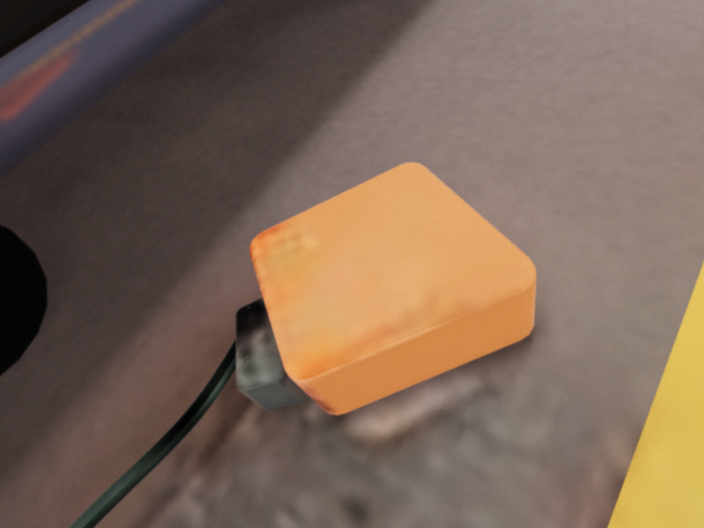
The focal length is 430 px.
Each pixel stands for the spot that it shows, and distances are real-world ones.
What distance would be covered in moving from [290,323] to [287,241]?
0.045 m

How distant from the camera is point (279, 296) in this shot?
0.622ft

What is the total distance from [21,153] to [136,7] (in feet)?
0.297

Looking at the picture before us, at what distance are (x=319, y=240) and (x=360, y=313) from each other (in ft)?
0.151

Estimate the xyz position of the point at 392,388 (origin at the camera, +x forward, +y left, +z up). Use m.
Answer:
(0.190, -0.018, -0.054)

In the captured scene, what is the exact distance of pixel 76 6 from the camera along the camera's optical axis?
18.7cm

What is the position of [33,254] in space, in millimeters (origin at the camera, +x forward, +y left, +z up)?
(267, 192, 6)

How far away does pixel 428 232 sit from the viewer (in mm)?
186

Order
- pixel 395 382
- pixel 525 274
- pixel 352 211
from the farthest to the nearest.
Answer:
pixel 352 211, pixel 395 382, pixel 525 274

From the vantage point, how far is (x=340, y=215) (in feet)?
0.681

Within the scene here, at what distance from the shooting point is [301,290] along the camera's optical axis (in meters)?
0.188

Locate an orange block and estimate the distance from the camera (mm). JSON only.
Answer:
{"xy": [315, 330], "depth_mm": 174}

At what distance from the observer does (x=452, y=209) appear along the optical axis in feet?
0.622

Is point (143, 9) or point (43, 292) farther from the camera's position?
point (43, 292)

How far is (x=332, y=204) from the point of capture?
0.702 ft

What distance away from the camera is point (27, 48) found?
183mm

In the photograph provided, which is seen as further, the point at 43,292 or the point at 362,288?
the point at 43,292

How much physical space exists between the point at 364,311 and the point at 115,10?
187mm
